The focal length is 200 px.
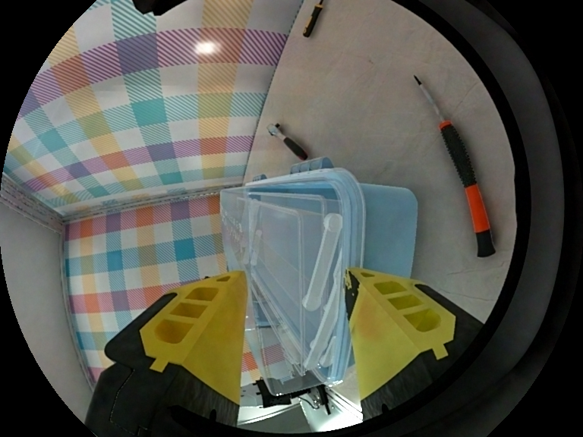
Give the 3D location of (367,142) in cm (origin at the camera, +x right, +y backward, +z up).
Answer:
(7.8, -18.5, 7.8)

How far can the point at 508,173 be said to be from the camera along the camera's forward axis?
2.77 inches

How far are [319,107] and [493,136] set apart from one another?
220 mm

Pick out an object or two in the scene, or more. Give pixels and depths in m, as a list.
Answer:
- blue storage box (263,218): 0.081 m
- hand file (310,24): 0.195 m
- wrench (276,133): 0.356 m
- screwdriver (459,163): 0.095 m

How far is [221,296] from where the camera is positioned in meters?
0.07

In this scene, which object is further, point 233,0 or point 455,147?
point 233,0

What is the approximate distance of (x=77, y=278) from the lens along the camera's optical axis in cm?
51.9

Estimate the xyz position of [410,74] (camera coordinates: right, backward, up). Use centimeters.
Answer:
(9.9, -11.7, 12.0)

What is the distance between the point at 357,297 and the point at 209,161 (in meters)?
0.72

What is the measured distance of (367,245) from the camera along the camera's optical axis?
0.10 m

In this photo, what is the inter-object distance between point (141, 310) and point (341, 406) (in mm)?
792

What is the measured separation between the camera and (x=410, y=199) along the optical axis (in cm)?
12.0

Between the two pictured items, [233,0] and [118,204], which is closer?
[233,0]

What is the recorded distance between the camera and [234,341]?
0.07 meters

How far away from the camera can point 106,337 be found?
497mm

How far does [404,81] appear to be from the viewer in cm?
12.5

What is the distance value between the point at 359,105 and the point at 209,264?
2.563 ft

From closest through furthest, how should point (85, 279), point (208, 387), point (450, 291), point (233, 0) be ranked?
1. point (208, 387)
2. point (450, 291)
3. point (233, 0)
4. point (85, 279)
